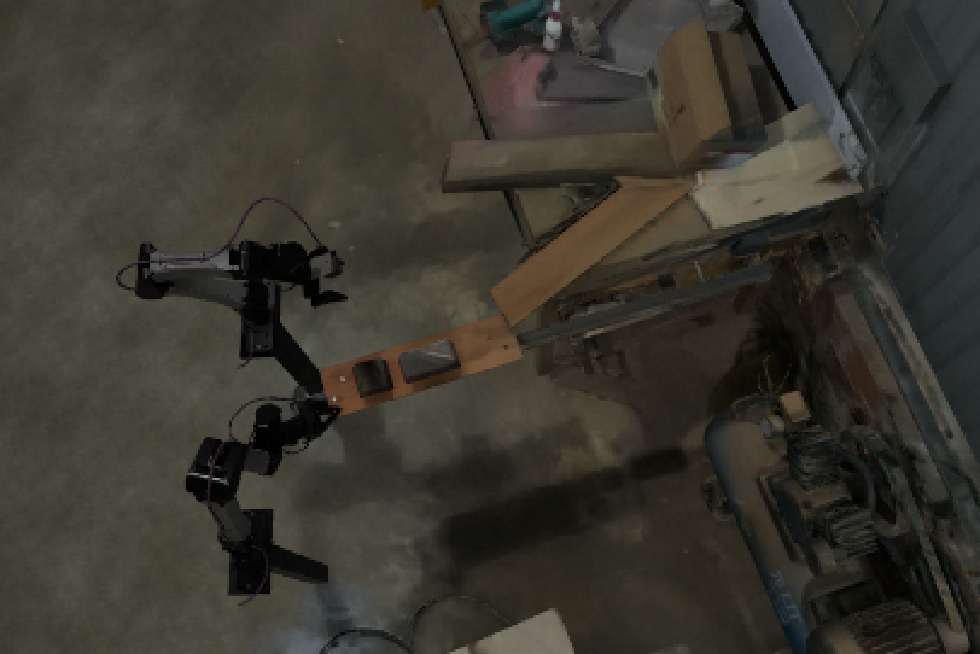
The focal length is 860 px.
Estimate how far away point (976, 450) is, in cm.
223.7
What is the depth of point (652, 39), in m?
2.436
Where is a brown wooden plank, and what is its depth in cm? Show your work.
Pixel: (493, 346)
Edges: (326, 394), (513, 335)
Apparent size = sqrt((513 - 326)**2 + (394 - 335)**2) = 196 px
True size ~ 50.0 cm
Distance from the camera = focal length * true size / apparent size = 860 * 50.0 / 196 = 219.4 cm
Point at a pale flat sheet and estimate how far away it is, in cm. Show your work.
Pixel: (739, 199)
Edges: (705, 223), (834, 147)
Apparent size = sqrt((834 - 705)**2 + (223 - 147)**2) = 150 px
True size ~ 41.4 cm
Distance from the camera = focal length * true size / apparent size = 860 * 41.4 / 150 = 237.4 cm
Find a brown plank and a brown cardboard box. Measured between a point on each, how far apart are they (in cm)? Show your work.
Brown plank: at (595, 232), depth ~ 226.5 cm
Brown cardboard box: at (703, 76), depth ~ 215.3 cm
Difference in the image plane ~ 45.1 cm
Depth difference = 226.5 - 215.3 = 11.2 cm
Total distance = sqrt(difference in the image plane**2 + depth difference**2) = sqrt(45.1**2 + 11.2**2) = 46.5 cm
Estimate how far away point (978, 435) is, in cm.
220.7
